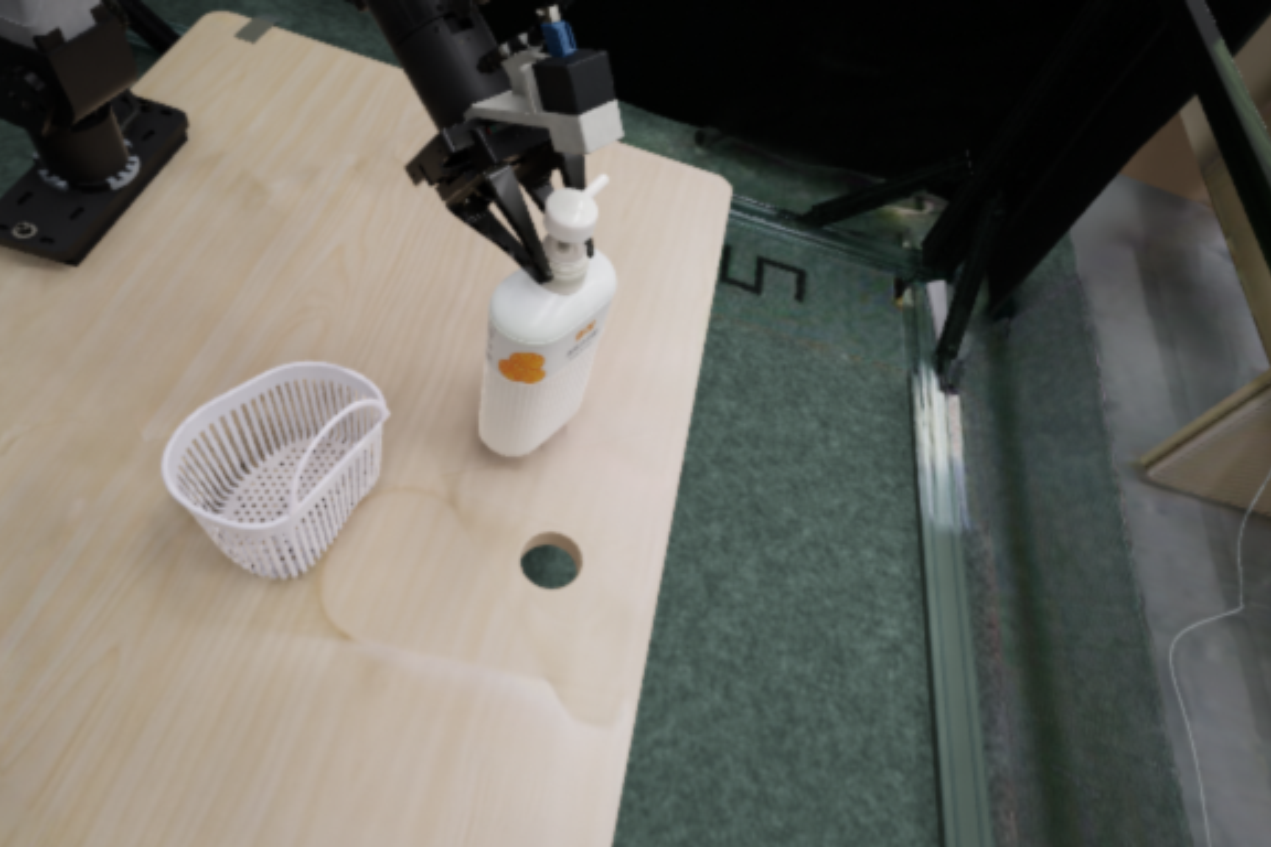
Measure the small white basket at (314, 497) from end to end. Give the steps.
True size ≈ 14.2 cm
Endpoints: (208, 533), (364, 377)
Size in pixels = √((364 - 208)² + (533 - 377)²) = 221 px
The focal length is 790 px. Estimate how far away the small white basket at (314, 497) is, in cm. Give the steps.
Depth = focal length × true size / size in pixels = 790 × 14.2 / 221 = 50.8 cm
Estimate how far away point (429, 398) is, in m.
0.679
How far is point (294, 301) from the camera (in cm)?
69.4
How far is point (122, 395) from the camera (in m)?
0.607
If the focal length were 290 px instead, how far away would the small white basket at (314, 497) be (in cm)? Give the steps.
Depth = focal length × true size / size in pixels = 290 × 14.2 / 221 = 18.6 cm
